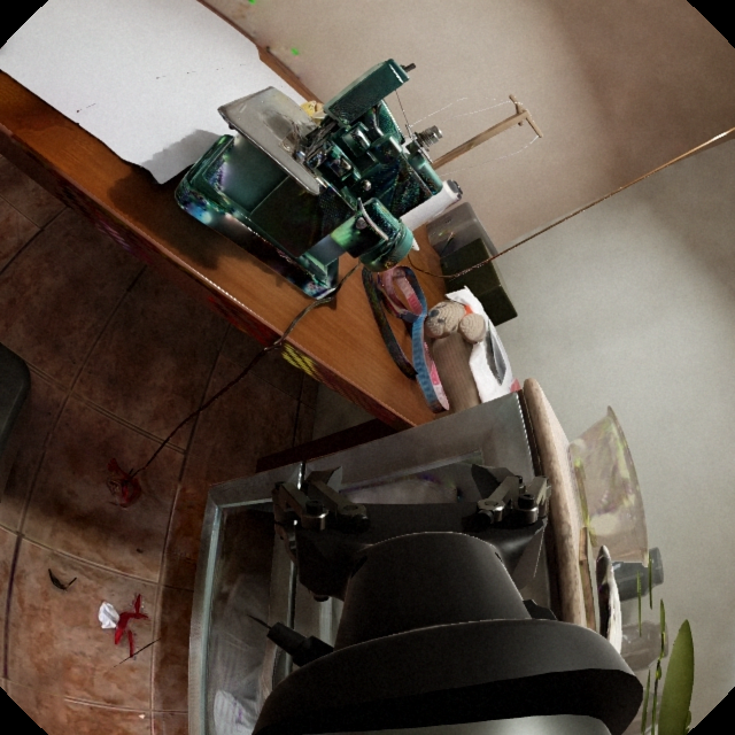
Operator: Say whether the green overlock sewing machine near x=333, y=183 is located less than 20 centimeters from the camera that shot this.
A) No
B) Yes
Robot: A
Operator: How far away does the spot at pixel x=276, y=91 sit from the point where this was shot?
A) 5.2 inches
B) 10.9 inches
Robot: B
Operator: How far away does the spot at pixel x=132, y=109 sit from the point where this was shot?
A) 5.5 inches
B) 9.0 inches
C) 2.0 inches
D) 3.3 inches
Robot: B
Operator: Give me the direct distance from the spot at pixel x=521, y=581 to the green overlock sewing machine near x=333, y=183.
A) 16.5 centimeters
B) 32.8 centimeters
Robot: B
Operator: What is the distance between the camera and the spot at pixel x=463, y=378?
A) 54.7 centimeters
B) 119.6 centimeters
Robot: A
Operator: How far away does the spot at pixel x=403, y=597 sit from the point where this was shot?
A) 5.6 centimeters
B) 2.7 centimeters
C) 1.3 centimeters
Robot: A
